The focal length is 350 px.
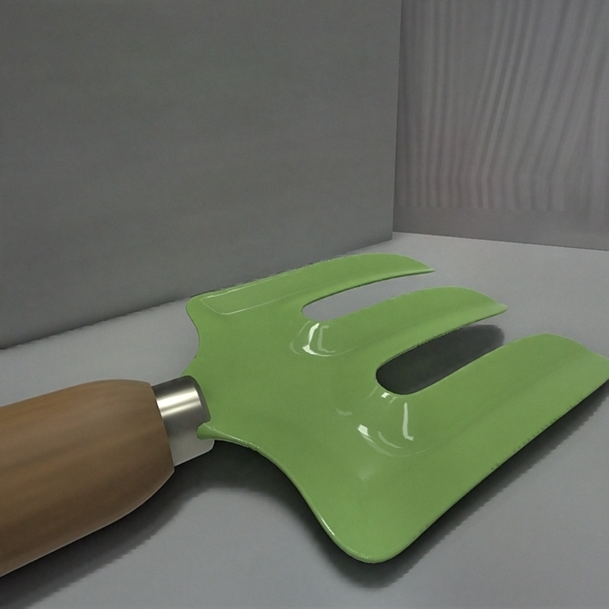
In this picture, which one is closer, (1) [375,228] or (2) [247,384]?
(2) [247,384]

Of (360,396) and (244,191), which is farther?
(244,191)

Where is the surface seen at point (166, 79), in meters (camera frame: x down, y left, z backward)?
(-0.083, 0.051, -0.131)

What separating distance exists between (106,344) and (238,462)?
0.246ft

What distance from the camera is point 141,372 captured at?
0.324ft

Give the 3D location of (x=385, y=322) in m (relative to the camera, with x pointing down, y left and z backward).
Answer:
(0.004, -0.020, -0.089)

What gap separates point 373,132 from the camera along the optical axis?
0.711 ft

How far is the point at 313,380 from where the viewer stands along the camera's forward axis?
0.242ft

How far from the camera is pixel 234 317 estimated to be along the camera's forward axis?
0.091 meters

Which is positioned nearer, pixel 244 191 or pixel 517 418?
pixel 517 418

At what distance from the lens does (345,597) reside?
45 millimetres

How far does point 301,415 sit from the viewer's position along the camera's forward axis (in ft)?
0.217

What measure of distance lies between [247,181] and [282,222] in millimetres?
29

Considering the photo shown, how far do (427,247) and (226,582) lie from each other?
21.8 cm

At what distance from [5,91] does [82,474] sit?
0.117 metres

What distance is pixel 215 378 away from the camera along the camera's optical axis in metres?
0.070

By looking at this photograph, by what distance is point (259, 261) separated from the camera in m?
0.179
